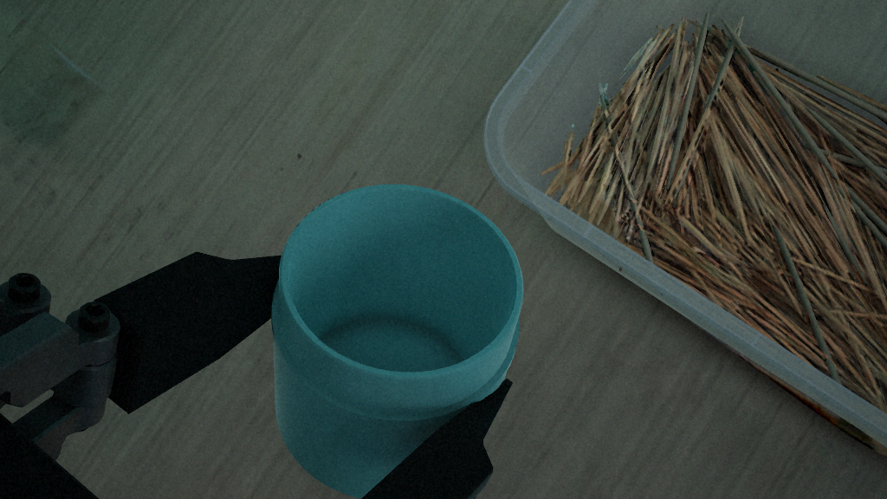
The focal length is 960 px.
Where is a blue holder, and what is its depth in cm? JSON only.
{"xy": [380, 371], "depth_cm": 17.6}
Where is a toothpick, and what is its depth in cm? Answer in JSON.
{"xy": [820, 158], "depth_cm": 30.3}
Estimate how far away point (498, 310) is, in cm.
21.0
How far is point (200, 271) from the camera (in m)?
0.191
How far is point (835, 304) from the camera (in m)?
0.290
